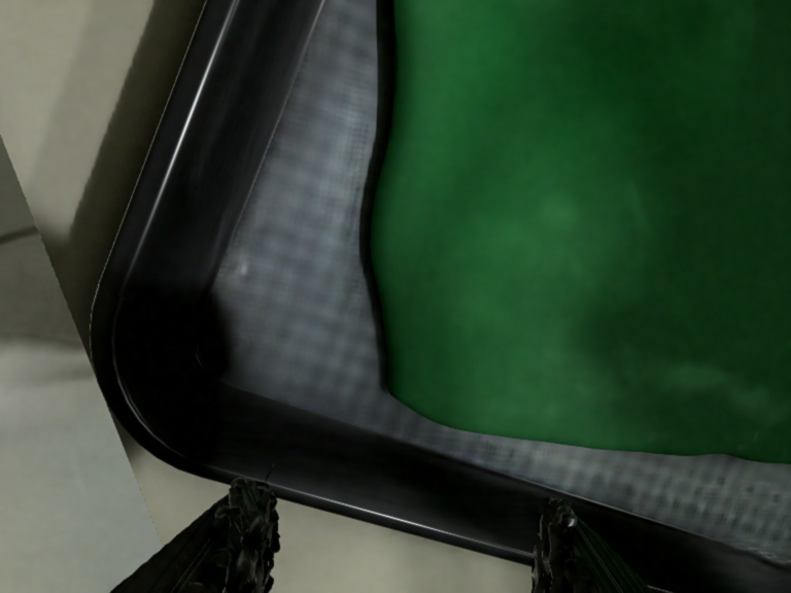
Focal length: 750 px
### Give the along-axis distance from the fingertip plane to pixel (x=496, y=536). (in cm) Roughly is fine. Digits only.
6

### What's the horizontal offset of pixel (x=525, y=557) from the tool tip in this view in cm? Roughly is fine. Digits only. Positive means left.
-3

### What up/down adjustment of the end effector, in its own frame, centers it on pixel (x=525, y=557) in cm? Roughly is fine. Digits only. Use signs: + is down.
6

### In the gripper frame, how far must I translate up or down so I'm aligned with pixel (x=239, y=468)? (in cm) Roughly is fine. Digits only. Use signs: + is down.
3

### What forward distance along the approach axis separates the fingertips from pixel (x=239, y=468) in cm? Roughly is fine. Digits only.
4

